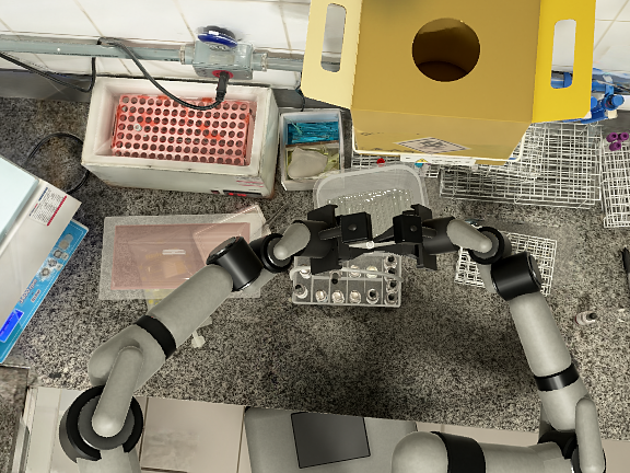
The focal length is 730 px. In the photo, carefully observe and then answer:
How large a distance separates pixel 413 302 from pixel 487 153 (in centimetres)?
45.3

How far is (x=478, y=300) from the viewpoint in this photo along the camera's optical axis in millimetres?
1416

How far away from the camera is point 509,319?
4.612ft

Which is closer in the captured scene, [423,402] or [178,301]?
[178,301]

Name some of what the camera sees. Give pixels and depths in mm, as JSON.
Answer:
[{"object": "white water bath", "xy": [100, 156], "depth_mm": 1346}]

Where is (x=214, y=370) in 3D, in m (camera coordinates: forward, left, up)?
(1.425, 0.194, -0.259)

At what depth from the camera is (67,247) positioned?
141.4 centimetres

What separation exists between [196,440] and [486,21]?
170.8cm

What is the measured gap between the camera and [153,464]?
2.24 meters

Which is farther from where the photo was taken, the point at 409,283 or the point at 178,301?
the point at 409,283

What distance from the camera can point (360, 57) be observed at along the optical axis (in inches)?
36.07

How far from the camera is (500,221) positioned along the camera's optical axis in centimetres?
144.2

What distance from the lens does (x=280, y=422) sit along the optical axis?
6.705 ft

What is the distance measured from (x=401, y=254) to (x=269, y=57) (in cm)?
38.7

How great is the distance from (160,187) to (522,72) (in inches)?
32.22

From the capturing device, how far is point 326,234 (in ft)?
3.58

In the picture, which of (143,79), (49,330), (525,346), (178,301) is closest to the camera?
(178,301)

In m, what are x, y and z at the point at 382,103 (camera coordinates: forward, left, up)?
(0.905, -0.083, 0.164)
